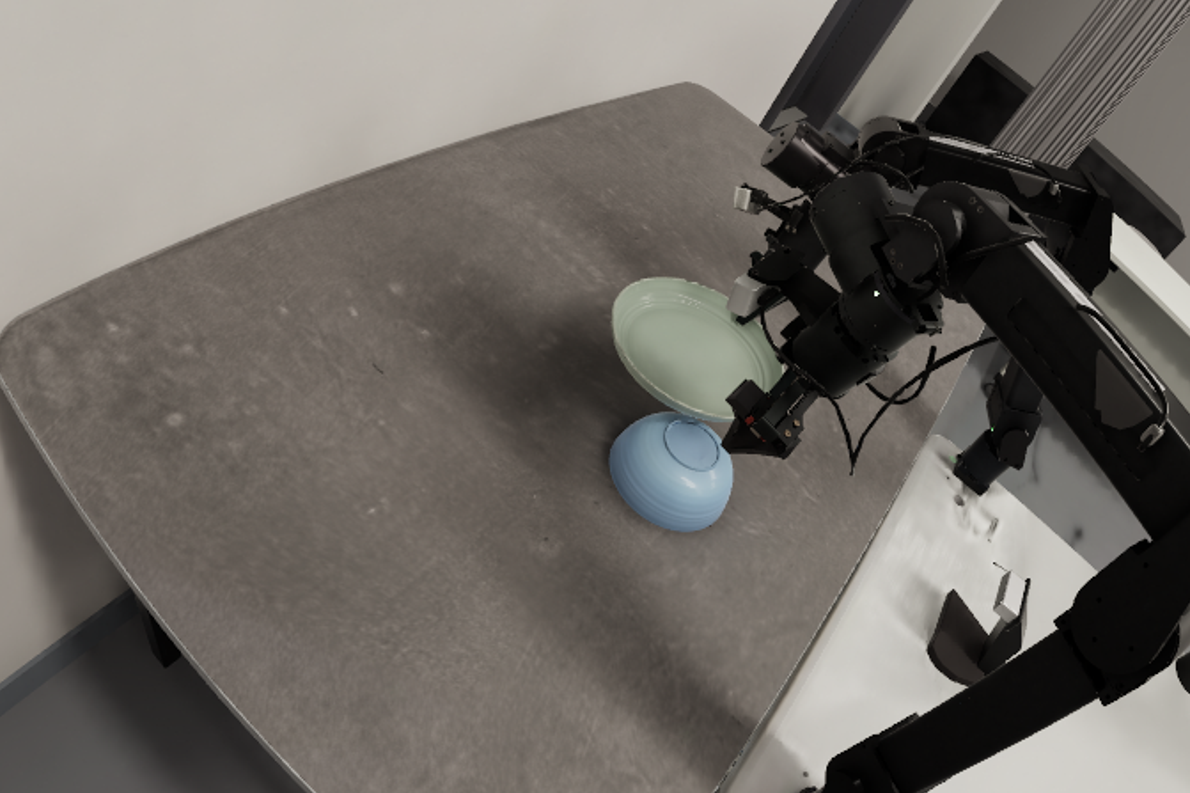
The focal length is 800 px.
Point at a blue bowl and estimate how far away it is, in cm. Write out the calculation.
Position in the image: (671, 447)
Edge pixels: (615, 441), (728, 498)
Span in pixels = sqrt((728 - 615)^2 + (498 - 441)^2) = 127 px
Physical span ≈ 12.9 cm
Depth = focal length * physical span / span in pixels = 800 * 12.9 / 127 = 81.3 cm
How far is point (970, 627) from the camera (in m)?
0.863
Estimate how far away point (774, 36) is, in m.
1.730
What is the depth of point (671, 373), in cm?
81.0
